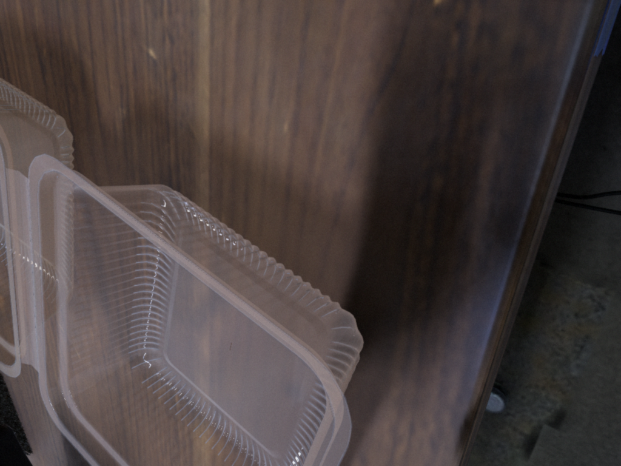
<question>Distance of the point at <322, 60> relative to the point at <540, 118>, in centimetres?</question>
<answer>6.0 centimetres</answer>
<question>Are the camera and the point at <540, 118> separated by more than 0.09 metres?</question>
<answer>yes</answer>
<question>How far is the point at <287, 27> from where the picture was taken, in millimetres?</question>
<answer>145 millimetres</answer>
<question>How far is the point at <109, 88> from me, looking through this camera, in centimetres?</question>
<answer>19.8 centimetres</answer>
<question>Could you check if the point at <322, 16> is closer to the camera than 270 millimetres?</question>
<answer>yes</answer>
